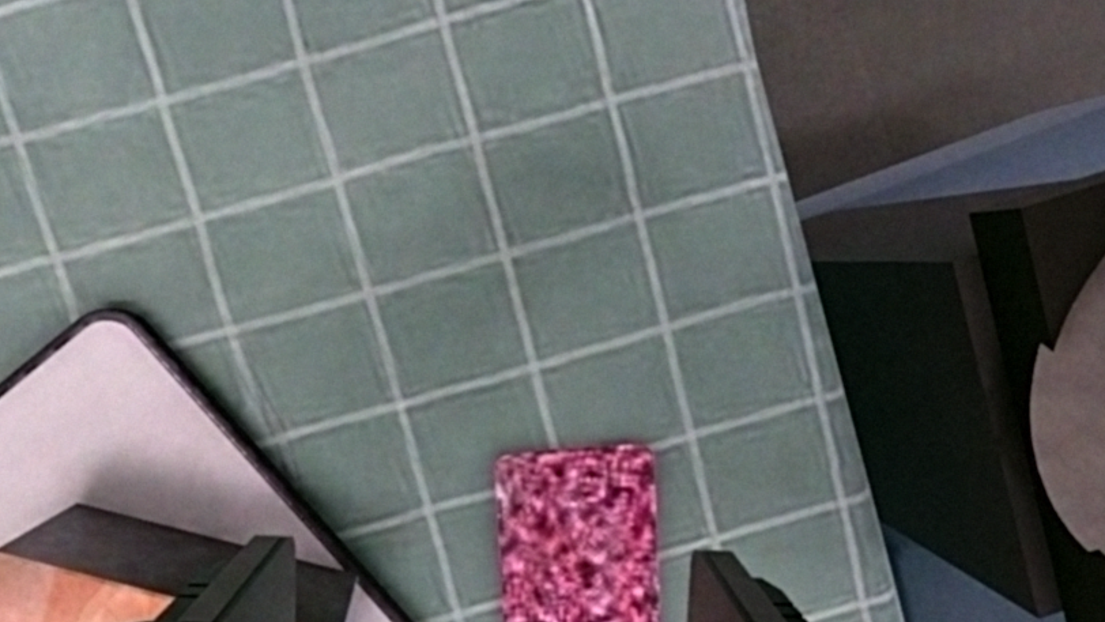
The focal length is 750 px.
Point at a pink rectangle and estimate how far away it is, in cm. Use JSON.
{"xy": [592, 528], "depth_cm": 26.3}
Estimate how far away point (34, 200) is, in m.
0.243
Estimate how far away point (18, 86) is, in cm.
24.0
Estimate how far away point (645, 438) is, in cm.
26.4
